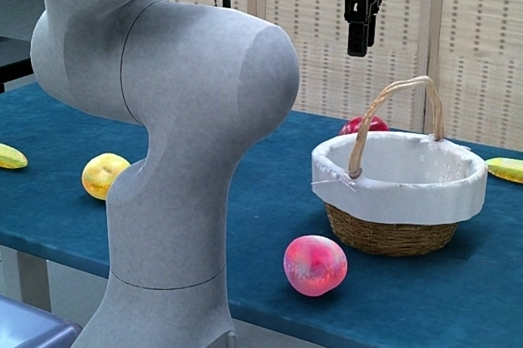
Does the basket @ (x=370, y=184) stretch wider than 90 mm?
[a] No [b] Yes
Answer:
[b]
100 mm of clearance, enough for the pink peach?
[a] No [b] Yes
Answer:
[b]
Could you estimate how far the pink peach is from the camera?
[a] 1111 mm [b] 2090 mm
Answer:
[a]
i need the depth for the basket @ (x=370, y=184)
[a] 1187 mm [b] 2233 mm
Answer:
[a]
